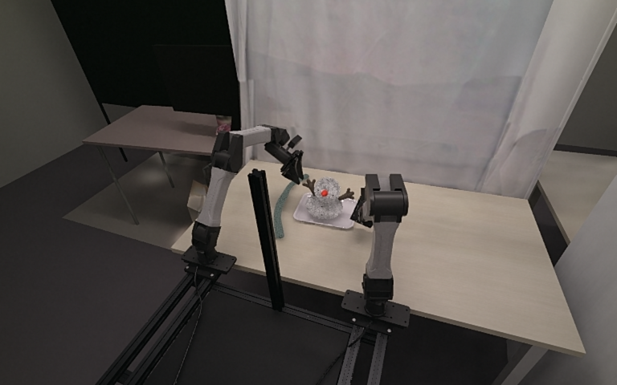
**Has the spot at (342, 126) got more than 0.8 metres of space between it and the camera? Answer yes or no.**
Yes

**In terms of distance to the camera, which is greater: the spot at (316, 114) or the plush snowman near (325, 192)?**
The spot at (316, 114)

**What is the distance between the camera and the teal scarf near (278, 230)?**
1.27 metres

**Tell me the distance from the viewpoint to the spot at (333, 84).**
1.40 metres

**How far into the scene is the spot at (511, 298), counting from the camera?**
1.00 metres

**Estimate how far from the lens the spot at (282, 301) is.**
0.99 metres

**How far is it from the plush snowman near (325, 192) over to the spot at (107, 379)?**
0.88 metres

